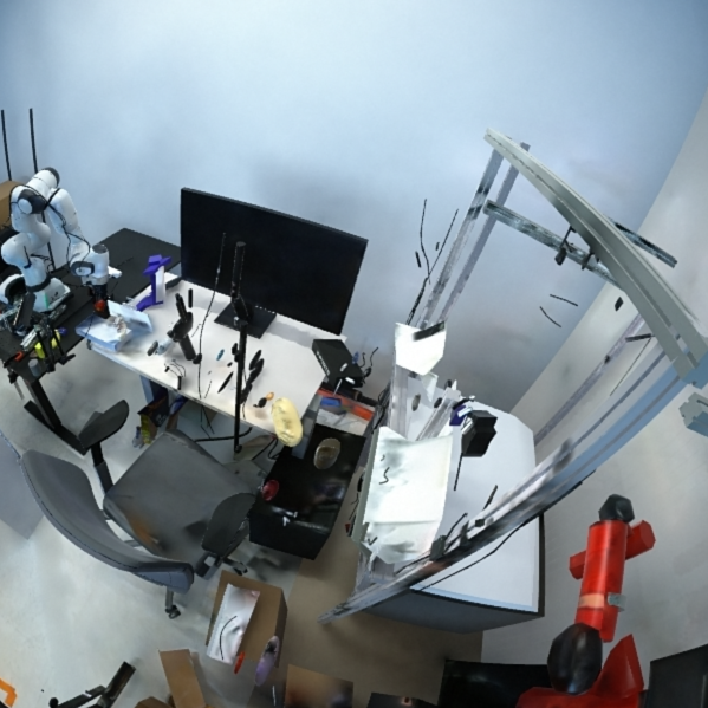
Let me know the depth of point 110,680. [feet]
3.2

Please determine how far apart point 69,640 and point 84,313 are. [feet]
5.1

How far away from the viewer does point 325,375 sit (feet)?
4.8

Please estimate how far point 325,375 lies from point 163,261. [feet]
2.6

In terms of depth, which comes first from the camera: point 183,383 or point 84,313?
point 183,383

Work out how far point 110,680 is from point 183,383. [feet]
4.7

What distance is point 163,261 from the camera at (feet)?
4.5

I'd like the distance from the camera to point 69,640. [feet]
3.3

